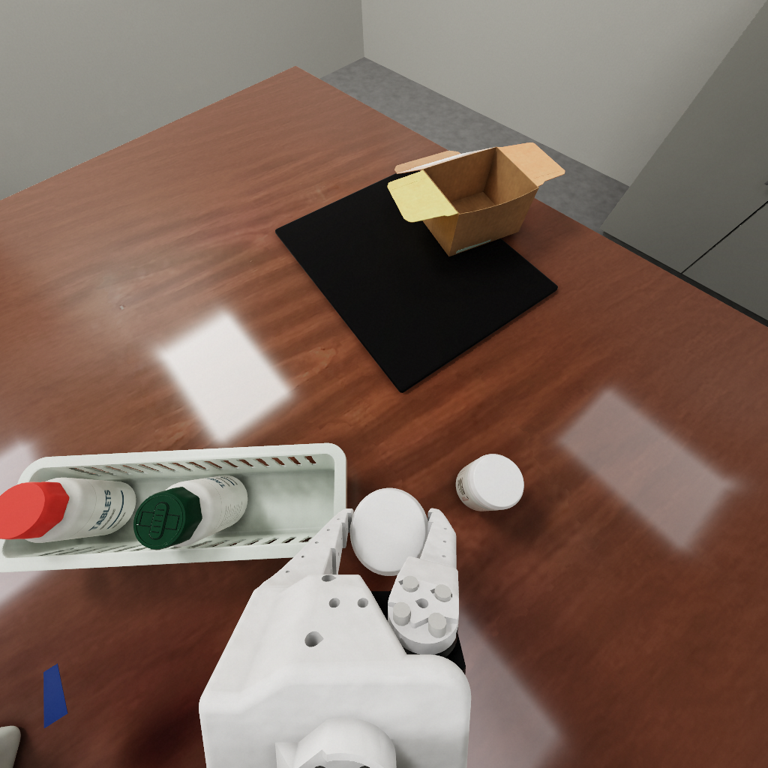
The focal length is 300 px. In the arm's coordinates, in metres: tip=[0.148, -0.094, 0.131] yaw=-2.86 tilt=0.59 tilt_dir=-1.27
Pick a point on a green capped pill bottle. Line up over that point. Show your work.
Green capped pill bottle: pixel (232, 500)
Going straight down, the gripper lands at: (383, 511)
Error right in the picture ≈ -0.123 m
Error up in the picture ≈ 0.010 m
Picture right, in the arm's axes = (cos(yaw), sin(yaw)) = (cos(-2.86), sin(-2.86)) = (-0.961, -0.278)
Picture up, in the arm's axes = (-sin(yaw), cos(yaw)) = (0.278, -0.961)
Move = error right * picture right + error up * picture up = -0.123 * (-0.961, -0.278) + 0.010 * (0.278, -0.961) = (0.121, 0.025) m
Target = tip + move = (0.148, -0.094) + (0.121, 0.025) = (0.269, -0.069) m
Distance to move = sqrt(0.121^2 + 0.025^2) = 0.124 m
Lined up to begin with (within 0.02 m)? 0.124 >= 0.02, so no
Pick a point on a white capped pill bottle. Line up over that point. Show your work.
White capped pill bottle: pixel (481, 481)
Going straight down, the gripper lands at: (383, 511)
Error right in the picture ≈ 0.075 m
Error up in the picture ≈ 0.022 m
Picture right, in the arm's axes = (cos(yaw), sin(yaw)) = (cos(-2.86), sin(-2.86)) = (-0.961, -0.278)
Picture up, in the arm's axes = (-sin(yaw), cos(yaw)) = (0.278, -0.961)
Move = error right * picture right + error up * picture up = 0.075 * (-0.961, -0.278) + 0.022 * (0.278, -0.961) = (-0.066, -0.042) m
Target = tip + move = (0.148, -0.094) + (-0.066, -0.042) = (0.082, -0.136) m
Distance to move = sqrt((-0.066)^2 + (-0.042)^2) = 0.078 m
Lined up to begin with (within 0.02 m)? 0.078 >= 0.02, so no
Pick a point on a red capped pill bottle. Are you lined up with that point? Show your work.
Red capped pill bottle: pixel (97, 499)
Going straight down, the gripper lands at: (383, 511)
Error right in the picture ≈ -0.226 m
Error up in the picture ≈ 0.010 m
Picture right, in the arm's axes = (cos(yaw), sin(yaw)) = (cos(-2.86), sin(-2.86)) = (-0.961, -0.278)
Picture up, in the arm's axes = (-sin(yaw), cos(yaw)) = (0.278, -0.961)
Move = error right * picture right + error up * picture up = -0.226 * (-0.961, -0.278) + 0.010 * (0.278, -0.961) = (0.220, 0.053) m
Target = tip + move = (0.148, -0.094) + (0.220, 0.053) = (0.368, -0.041) m
Distance to move = sqrt(0.220^2 + 0.053^2) = 0.226 m
Lined up (within 0.02 m)? 0.226 >= 0.02, so no
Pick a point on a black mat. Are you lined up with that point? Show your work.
Black mat: pixel (379, 274)
Going straight down, the gripper lands at: (383, 511)
Error right in the picture ≈ -0.006 m
Error up in the picture ≈ 0.275 m
Picture right, in the arm's axes = (cos(yaw), sin(yaw)) = (cos(-2.86), sin(-2.86)) = (-0.961, -0.278)
Picture up, in the arm's axes = (-sin(yaw), cos(yaw)) = (0.278, -0.961)
Move = error right * picture right + error up * picture up = -0.006 * (-0.961, -0.278) + 0.275 * (0.278, -0.961) = (0.082, -0.263) m
Target = tip + move = (0.148, -0.094) + (0.082, -0.263) = (0.230, -0.357) m
Distance to move = sqrt(0.082^2 + (-0.263)^2) = 0.275 m
Lined up (within 0.02 m)? 0.275 >= 0.02, so no
